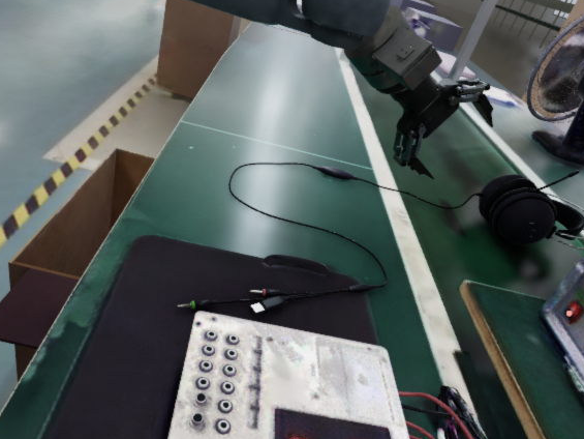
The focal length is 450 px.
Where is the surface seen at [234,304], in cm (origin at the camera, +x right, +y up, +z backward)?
(-6.4, -9.3, -48.7)

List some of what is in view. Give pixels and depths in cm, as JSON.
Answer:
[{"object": "dark headset", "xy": [528, 212], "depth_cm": 77.0}, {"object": "black headset cable", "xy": [266, 308], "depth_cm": 48.6}]

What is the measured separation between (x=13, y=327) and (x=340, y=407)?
14.84 inches

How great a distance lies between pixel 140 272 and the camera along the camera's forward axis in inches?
19.12

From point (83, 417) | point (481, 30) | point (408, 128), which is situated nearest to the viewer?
point (83, 417)

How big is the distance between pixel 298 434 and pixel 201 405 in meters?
0.069

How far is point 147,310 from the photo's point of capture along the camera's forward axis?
1.464 feet

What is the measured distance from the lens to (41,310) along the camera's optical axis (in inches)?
20.28

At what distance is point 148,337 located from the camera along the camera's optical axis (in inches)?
16.53

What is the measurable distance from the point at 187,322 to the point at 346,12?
13.72 inches

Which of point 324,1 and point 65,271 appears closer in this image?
point 324,1

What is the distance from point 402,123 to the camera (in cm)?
59.9

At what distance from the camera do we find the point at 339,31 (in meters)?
0.473

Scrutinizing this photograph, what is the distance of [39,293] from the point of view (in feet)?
1.753

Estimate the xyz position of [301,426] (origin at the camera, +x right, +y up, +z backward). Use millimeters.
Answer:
(6, -143, -310)

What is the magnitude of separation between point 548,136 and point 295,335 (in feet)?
4.551

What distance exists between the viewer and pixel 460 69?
1.733 metres

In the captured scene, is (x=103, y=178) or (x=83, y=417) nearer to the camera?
(x=83, y=417)
